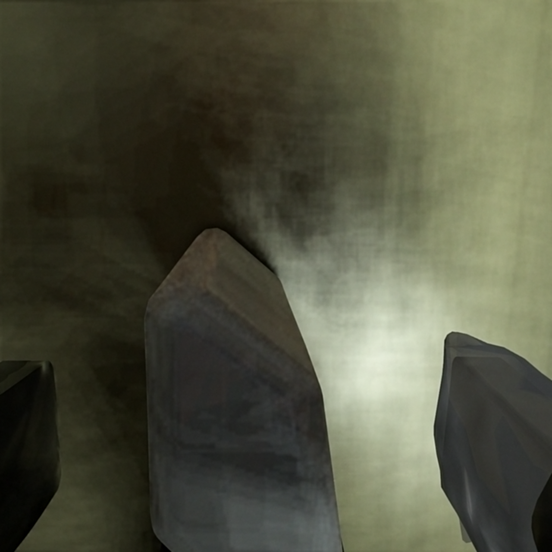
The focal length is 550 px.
Operator: Compared with point (128,516), is the grey faceted block seen at (223,406) farther from the camera? Write 1 for yes and 0 for no.
Robot: 0
Operator: Going by depth from the camera, is point (535,321) the nearer one relative to point (259,365)? Write 1 for yes and 0 for no.
Robot: 0
Operator: Tell me how far into the scene point (101,354) sits, measured from the camera. Use cm.
Robot: 15.4 cm
Operator: Work out how far the grey faceted block seen at (223,406) is from point (259,365). Use cm.
Robot: 0.7 cm
Operator: Give me the range from the camera to point (228,45). Use cm.
Robot: 13.9 cm
Operator: Could you check which is nearer to the camera, point (369,550) or point (309,72)?
Robot: point (309,72)
